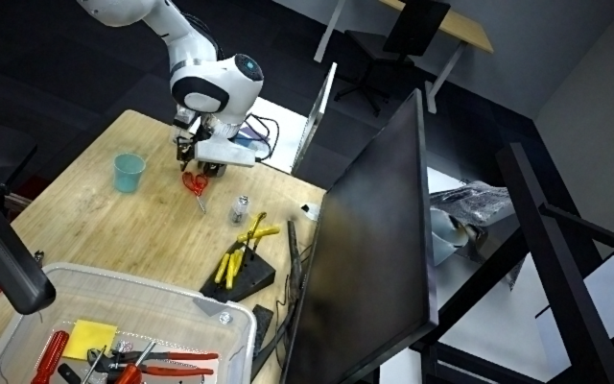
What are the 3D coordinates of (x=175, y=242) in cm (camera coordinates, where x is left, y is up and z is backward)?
(32.7, -12.5, -114.0)

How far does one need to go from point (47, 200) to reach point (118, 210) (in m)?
0.16

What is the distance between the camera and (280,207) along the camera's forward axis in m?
1.38

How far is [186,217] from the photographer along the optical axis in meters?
1.21

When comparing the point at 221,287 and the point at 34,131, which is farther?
the point at 34,131

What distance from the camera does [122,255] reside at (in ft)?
3.46

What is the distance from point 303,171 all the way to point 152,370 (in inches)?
83.95

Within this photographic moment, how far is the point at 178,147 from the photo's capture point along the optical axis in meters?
1.05

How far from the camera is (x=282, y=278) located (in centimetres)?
118.4

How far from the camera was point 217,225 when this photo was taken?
1235mm

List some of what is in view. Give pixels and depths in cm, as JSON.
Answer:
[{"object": "small clear container", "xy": [243, 205], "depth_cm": 121.0}, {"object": "teal cup", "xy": [123, 174], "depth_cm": 114.1}, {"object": "black monitor", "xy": [363, 218], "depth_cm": 98.3}, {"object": "red nut driver", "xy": [45, 366], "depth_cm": 80.2}]

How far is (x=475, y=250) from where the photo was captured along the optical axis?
1405 millimetres

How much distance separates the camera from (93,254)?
40.55 inches

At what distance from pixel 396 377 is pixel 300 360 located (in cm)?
27.1

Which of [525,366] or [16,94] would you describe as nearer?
[525,366]

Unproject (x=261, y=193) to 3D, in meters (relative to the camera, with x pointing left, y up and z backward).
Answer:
(0.138, -0.004, -1.396)

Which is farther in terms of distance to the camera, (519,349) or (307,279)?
(519,349)

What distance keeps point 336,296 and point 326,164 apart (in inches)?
88.30
